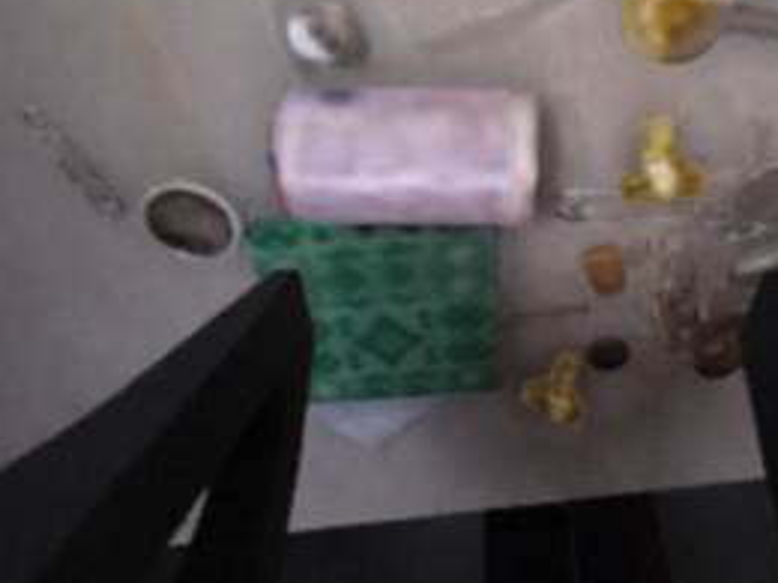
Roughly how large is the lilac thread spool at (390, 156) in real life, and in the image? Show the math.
True size ≈ 4.9 cm
Opposite edges: (267, 156), (537, 156)
Apparent size = 537 − 267 = 270 px
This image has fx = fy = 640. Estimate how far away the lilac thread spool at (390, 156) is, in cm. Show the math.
Distance from the camera = focal length × true size ÷ apparent size = 640 × 4.9 ÷ 270 = 11.6 cm
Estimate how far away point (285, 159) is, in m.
0.113
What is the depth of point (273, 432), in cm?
7.5
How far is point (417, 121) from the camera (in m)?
0.113
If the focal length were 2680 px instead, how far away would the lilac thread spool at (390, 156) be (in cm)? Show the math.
Distance from the camera = focal length × true size ÷ apparent size = 2680 × 4.9 ÷ 270 = 48.6 cm
